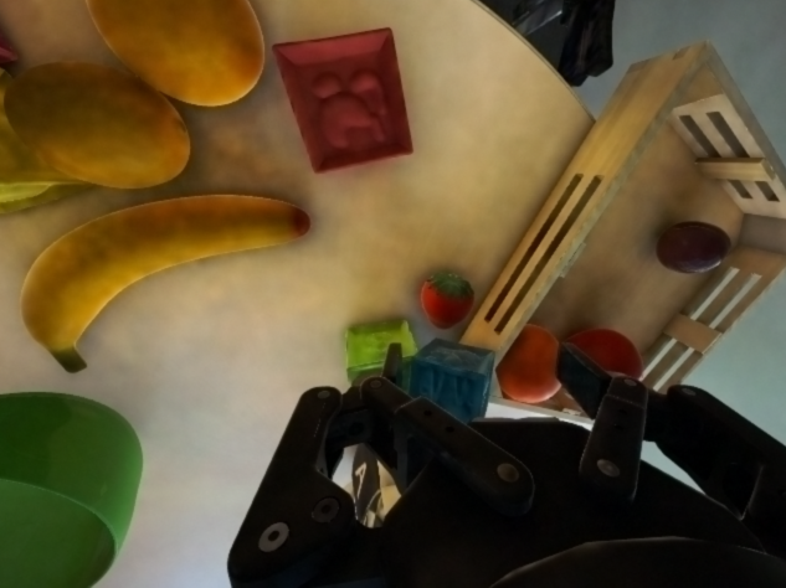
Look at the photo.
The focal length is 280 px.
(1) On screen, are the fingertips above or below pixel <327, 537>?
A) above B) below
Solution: A
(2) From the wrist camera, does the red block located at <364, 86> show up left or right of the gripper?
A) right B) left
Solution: B
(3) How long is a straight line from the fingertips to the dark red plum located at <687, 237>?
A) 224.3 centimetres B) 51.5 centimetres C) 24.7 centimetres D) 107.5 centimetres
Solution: C
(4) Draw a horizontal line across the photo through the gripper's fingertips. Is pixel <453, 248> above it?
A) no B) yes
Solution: B
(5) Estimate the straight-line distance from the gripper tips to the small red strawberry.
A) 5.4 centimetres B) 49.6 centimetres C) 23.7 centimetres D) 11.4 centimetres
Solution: A
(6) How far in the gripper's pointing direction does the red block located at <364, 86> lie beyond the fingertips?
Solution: 0.6 centimetres.
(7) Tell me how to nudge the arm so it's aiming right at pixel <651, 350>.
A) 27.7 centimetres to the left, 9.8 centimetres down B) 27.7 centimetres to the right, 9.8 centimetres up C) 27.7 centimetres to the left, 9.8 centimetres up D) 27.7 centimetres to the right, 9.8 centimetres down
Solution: D
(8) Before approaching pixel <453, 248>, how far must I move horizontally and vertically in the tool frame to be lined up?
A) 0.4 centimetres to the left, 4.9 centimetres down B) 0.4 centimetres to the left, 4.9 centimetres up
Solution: B
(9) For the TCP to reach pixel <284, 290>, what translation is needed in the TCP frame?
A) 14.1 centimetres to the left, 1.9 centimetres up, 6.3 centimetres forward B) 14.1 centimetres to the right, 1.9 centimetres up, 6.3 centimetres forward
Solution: A
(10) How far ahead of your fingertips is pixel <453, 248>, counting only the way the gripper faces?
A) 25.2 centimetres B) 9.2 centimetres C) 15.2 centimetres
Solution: B
